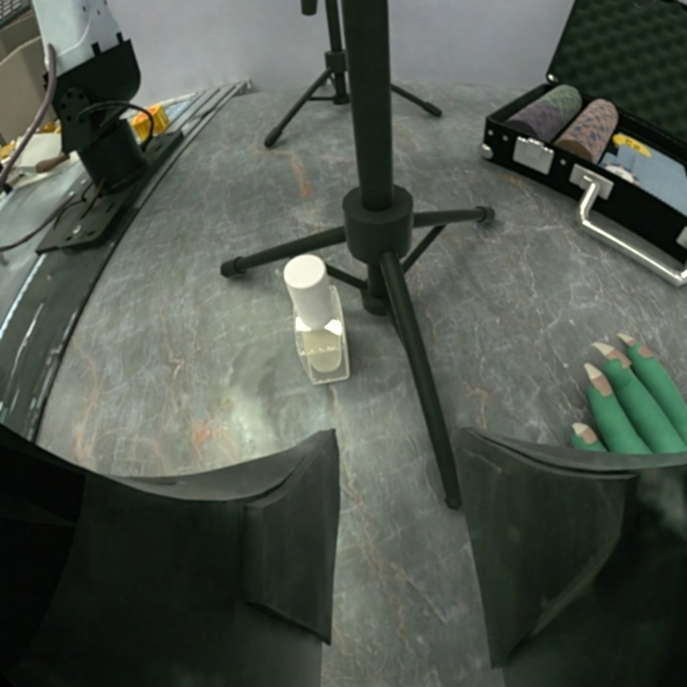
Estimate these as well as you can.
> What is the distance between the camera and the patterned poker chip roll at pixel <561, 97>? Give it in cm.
28.2 centimeters
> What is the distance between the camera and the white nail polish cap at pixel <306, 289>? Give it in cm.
12.2 centimeters
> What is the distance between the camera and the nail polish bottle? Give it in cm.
14.5 centimeters
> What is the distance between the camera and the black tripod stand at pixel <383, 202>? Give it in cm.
12.3 centimeters
